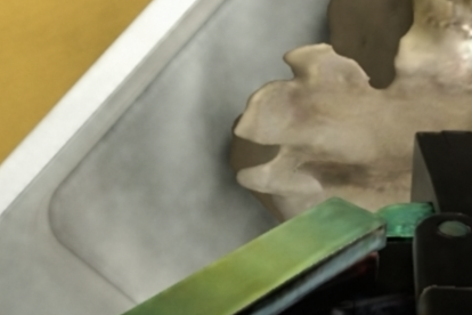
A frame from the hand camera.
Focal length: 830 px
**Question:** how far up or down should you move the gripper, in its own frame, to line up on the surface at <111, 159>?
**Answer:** Shift 5.8 cm down.

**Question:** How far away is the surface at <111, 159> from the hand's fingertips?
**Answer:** The surface at <111, 159> is 17.7 cm away.

